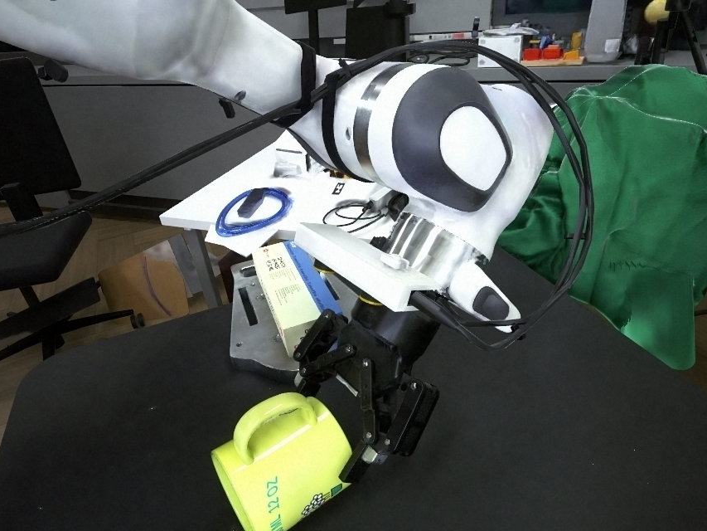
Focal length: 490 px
Can you tell me which is farther away, the surface at column 162, row 0 or the yellow green mug at column 295, row 476? Answer: yellow green mug at column 295, row 476
Please compare the surface at column 296, row 206 and the surface at column 422, row 232 and say which is nearer to the camera. Answer: surface at column 422, row 232
Depth-wise, the surface at column 154, row 408 or the surface at column 680, row 94: which comes first? Answer: surface at column 154, row 408
Please verify whether the lens is less than 100 centimetres from the surface at column 500, row 428. Answer: yes
the depth at the surface at column 356, row 229? Report lengths in cm. Number only. Answer: 89.7
What is the direct line distance between the surface at column 356, row 229 and the yellow green mug at column 295, row 476? Report lengths in cm. Number only. Answer: 56.8
